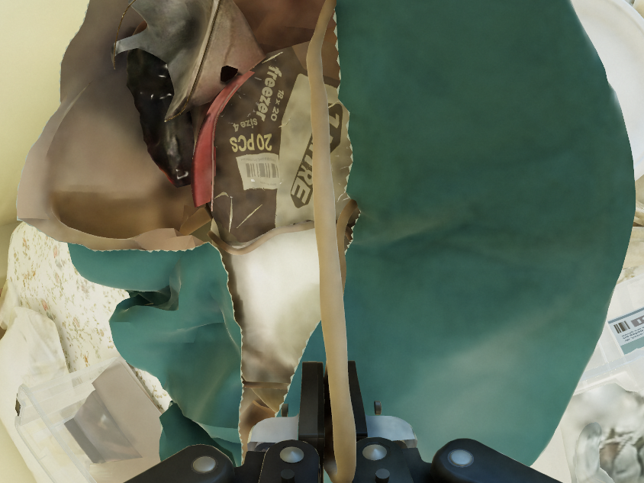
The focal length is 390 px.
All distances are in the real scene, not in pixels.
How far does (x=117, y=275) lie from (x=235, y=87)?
5.27 inches

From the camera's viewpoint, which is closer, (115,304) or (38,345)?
(115,304)

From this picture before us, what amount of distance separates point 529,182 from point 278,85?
0.369ft

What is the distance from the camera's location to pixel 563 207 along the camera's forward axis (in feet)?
0.404

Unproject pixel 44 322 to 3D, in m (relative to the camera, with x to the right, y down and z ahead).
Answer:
(-0.771, 0.234, 0.871)

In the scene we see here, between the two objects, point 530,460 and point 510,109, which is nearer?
point 510,109

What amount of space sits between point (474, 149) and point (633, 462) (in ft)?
1.846

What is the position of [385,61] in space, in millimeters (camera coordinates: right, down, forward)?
(19, -52, 102)

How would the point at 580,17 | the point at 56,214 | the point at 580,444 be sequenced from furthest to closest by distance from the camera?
the point at 580,444, the point at 580,17, the point at 56,214

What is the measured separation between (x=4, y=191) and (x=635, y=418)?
183.6 cm

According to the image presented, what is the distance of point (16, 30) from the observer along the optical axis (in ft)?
1.803

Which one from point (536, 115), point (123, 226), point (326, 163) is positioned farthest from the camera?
point (123, 226)

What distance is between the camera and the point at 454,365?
15.1cm

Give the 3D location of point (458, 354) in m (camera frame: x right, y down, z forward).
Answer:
(0.057, 0.047, 0.150)

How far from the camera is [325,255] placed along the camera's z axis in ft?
0.202

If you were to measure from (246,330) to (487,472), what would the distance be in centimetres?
17.1

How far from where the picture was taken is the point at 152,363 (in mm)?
252

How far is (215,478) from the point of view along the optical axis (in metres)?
0.066

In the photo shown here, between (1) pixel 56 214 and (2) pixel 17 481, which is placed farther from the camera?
(2) pixel 17 481

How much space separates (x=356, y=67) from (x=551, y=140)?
65 millimetres

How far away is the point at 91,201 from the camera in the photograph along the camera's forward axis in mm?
207

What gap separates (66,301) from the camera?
879 mm

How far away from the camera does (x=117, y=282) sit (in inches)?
8.53
